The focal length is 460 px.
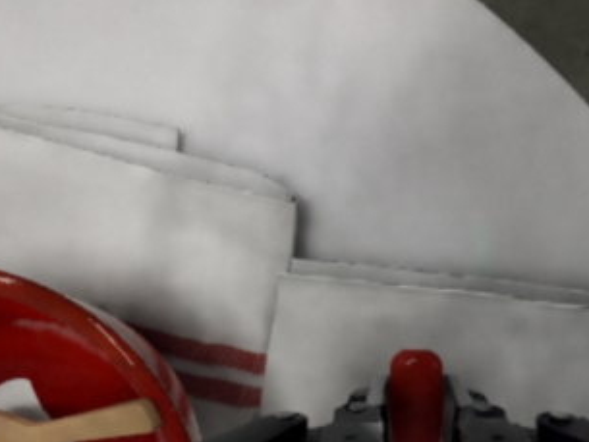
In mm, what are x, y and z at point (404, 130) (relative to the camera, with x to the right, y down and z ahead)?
(49, -37, 183)

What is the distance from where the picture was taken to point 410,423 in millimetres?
144

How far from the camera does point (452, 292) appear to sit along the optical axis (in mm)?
167

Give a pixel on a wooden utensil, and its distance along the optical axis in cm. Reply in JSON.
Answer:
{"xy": [136, 417], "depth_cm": 15.0}

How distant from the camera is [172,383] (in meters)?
0.172

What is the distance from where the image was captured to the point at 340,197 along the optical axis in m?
0.192

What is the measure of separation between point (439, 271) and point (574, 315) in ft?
0.182

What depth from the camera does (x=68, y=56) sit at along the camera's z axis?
0.221 meters

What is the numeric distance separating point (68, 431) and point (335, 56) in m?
0.165

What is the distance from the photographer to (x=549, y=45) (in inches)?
30.22

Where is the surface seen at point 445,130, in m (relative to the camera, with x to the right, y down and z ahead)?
(0.065, -0.037, 0.178)

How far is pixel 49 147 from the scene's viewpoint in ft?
0.689

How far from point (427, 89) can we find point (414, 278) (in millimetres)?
77

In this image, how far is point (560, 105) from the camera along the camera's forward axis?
0.164m
